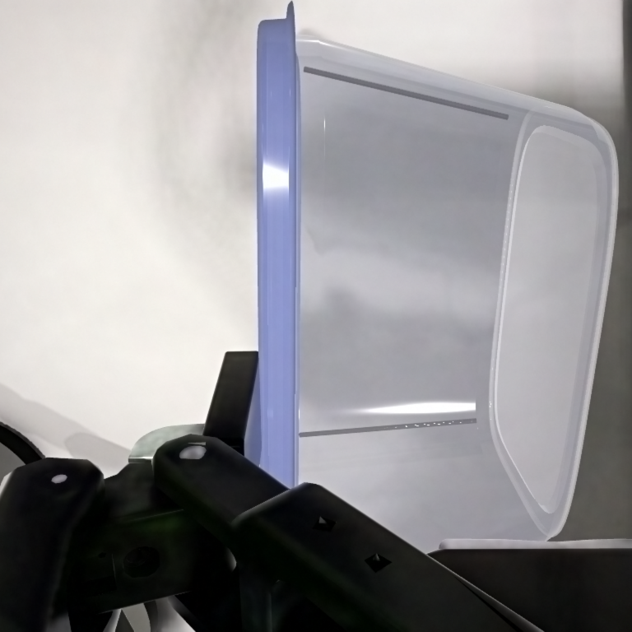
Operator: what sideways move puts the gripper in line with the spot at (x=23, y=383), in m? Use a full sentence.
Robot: To be in line with the spot at (x=23, y=383), the fingertips should slide 0.152 m to the left.
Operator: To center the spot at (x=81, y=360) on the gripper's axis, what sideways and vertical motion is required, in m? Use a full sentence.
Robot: The sideways and vertical offset from the gripper's axis to the spot at (x=81, y=360) is 0.125 m to the left and 0.054 m down.
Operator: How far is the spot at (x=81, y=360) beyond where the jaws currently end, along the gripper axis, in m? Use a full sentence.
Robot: The remaining forward travel before the fingers are even with the spot at (x=81, y=360) is 0.119 m.
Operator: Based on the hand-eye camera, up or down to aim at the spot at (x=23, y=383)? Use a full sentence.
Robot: To line up on the spot at (x=23, y=383), the camera view shows the gripper should go down.
